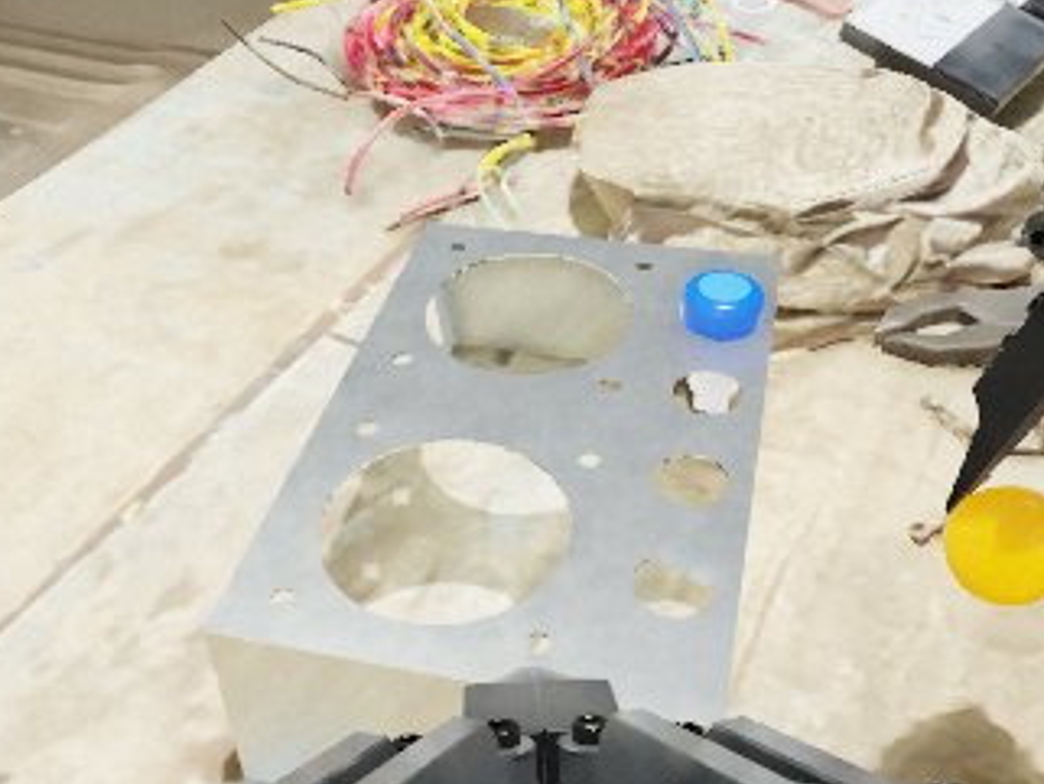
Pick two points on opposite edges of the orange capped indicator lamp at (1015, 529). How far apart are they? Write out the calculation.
True size ≈ 2.7 cm
Edge pixels: (991, 604), (1029, 488)
Apparent size = √((1029 − 991)² + (604 − 488)²) = 122 px
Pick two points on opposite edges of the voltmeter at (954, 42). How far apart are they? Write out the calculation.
True size ≈ 9.0 cm
Edge pixels: (870, 0), (1030, 80)
Apparent size = √((1030 − 870)² + (80 − 0)²) = 179 px
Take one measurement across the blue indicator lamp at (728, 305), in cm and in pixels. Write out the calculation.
True size ≈ 2.7 cm
Edge pixels: (679, 305), (763, 305)
Apparent size = 763 − 679 = 84 px
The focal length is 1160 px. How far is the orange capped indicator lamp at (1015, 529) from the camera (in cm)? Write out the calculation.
Distance from the camera = focal length × true size / apparent size = 1160 × 2.7 / 122 = 25.7 cm
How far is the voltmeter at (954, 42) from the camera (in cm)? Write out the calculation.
Distance from the camera = focal length × true size / apparent size = 1160 × 9.0 / 179 = 58.3 cm
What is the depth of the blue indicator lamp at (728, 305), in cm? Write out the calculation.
Distance from the camera = focal length × true size / apparent size = 1160 × 2.7 / 84 = 37.3 cm
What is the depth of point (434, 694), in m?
0.292
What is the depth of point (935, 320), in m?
0.476
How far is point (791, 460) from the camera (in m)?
0.428
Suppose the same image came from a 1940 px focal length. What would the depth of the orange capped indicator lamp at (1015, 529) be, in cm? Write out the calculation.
Distance from the camera = focal length × true size / apparent size = 1940 × 2.7 / 122 = 42.9 cm
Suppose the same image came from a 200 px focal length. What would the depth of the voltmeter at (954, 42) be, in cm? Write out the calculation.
Distance from the camera = focal length × true size / apparent size = 200 × 9.0 / 179 = 10.1 cm
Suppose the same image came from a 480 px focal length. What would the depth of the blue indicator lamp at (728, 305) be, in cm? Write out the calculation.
Distance from the camera = focal length × true size / apparent size = 480 × 2.7 / 84 = 15.4 cm
